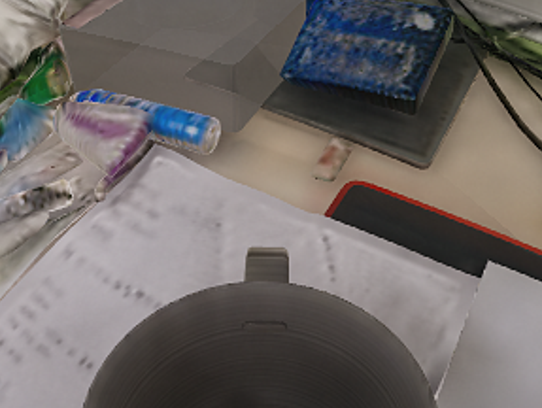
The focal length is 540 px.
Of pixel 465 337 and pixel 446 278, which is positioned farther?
pixel 446 278

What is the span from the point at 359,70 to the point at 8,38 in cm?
25.3

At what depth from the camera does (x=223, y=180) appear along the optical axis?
1.076ft

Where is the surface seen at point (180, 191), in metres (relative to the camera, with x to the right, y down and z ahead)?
(-0.054, -0.008, 0.320)

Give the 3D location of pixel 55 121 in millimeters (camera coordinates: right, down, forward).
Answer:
(-137, -54, 326)

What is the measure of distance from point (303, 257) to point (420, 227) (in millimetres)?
72

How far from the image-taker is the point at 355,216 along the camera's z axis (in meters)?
0.31

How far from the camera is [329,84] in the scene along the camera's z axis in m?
0.37

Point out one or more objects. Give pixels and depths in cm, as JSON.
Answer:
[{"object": "blue small box", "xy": [382, 74], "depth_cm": 36.1}]

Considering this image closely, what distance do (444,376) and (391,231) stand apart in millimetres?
96

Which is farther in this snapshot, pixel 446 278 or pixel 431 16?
pixel 431 16

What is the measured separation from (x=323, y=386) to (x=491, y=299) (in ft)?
0.45

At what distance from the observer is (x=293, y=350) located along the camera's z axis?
0.16 m

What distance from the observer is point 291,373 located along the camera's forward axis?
164mm

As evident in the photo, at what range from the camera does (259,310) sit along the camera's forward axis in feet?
0.49

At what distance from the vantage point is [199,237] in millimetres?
296

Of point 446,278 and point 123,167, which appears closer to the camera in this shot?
point 446,278

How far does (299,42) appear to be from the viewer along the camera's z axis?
15.74 inches
